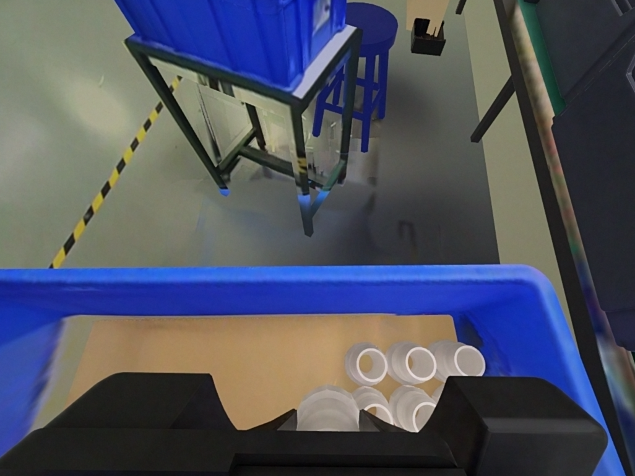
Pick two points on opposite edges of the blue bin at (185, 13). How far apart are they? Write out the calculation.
Actual size ≈ 51.9 cm
Opposite edges: (130, 26), (343, 26)
Apparent size = 343 - 130 = 213 px
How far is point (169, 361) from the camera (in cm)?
26.6
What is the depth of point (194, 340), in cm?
27.5
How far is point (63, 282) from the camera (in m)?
0.175
